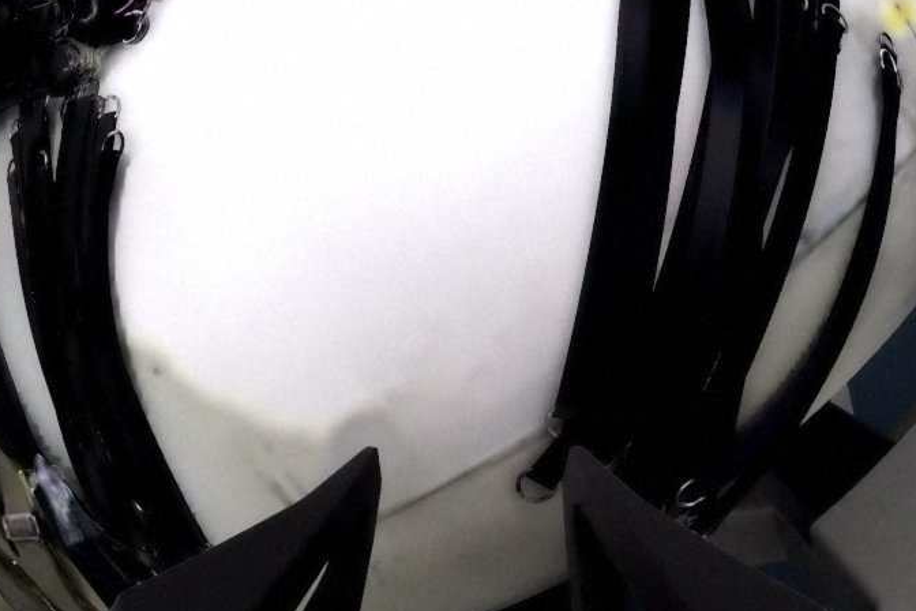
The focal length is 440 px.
Prompt: Relative to the gripper, how far over to the left or right is the black strap at pixel (631, 310) in m? Roughly is fine.
Response: 0.08 m to the right or so.

Prompt: distance from fingertips to point (436, 273) in m? Roughly is fine.
Response: 0.12 m from the fingertips.

Prompt: To grab point (724, 74), do I steer left or right?
Response: Right, no doubt.

Prompt: What's the end-effector-frame vertical offset between the gripper's line and point (724, 74) in m? Roughly is fine.
Response: Approximately 0.12 m up.

Prompt: Checking: how far is the black strap at pixel (631, 310) from my camera right now in m? Roughly is fine.
Response: That's 0.20 m.

Prompt: How much reach is still needed along the approach axis to get level with point (754, 401) in m? Roughly is fine.
Response: Approx. 0.10 m.

Prompt: sideways offset point (754, 401) vs gripper
In m, please. Roughly is fine.
Response: About 0.17 m to the right.

